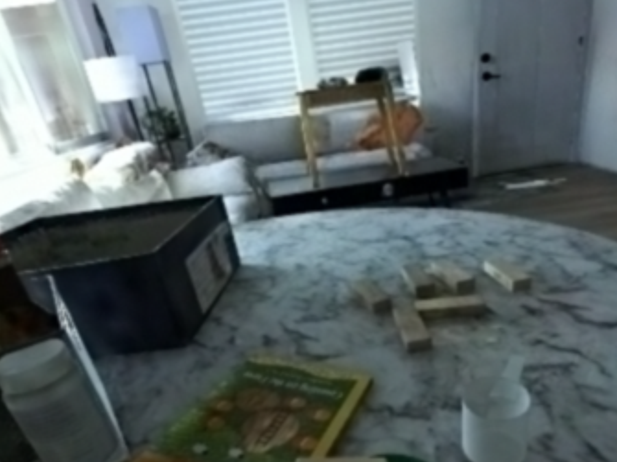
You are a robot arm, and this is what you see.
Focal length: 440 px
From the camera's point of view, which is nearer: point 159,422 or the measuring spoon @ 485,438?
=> The measuring spoon @ 485,438
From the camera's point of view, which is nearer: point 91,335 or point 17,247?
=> Point 91,335
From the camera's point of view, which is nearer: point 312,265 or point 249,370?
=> Point 249,370
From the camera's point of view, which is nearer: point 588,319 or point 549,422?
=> Point 549,422
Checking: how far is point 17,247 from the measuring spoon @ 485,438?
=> Roughly 71.6 cm
